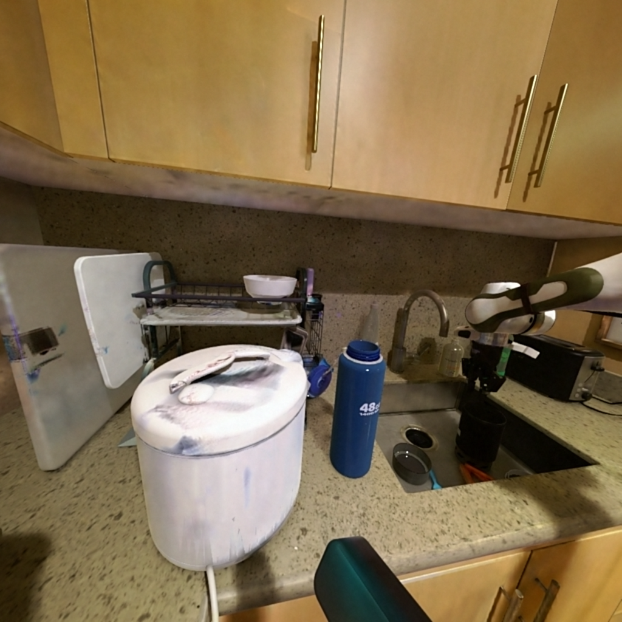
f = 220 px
Say the depth of the blue water bottle seen at <358, 368>.
Roughly 395 mm from the viewpoint.
whether point <524, 512> is farther from the viewer than the soap pump bottle seen at <451, 357>
No.
please estimate depth for the white rice cooker seen at <193, 468>
Somewhere near 254 mm.
What's the range from the camera to the dish rack seen at <269, 317>?
The camera is 642 mm from the dish rack seen at <269, 317>.
